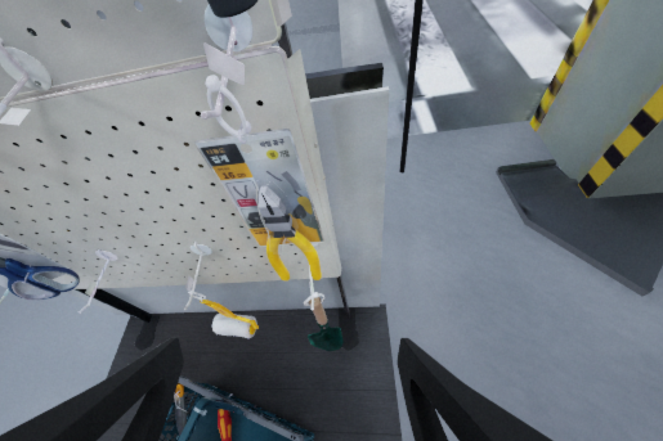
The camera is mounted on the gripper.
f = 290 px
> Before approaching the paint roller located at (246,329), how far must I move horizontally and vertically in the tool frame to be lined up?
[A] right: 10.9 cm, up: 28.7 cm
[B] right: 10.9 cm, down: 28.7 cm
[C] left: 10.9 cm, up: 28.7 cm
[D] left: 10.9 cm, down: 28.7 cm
D
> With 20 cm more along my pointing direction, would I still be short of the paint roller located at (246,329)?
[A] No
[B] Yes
B
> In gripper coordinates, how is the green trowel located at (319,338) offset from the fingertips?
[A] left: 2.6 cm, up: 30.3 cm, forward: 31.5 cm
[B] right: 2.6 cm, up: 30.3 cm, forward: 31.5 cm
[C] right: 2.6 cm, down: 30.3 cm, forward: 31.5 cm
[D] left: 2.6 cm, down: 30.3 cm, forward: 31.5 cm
C
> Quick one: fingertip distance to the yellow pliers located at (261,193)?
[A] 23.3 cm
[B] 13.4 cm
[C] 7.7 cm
B
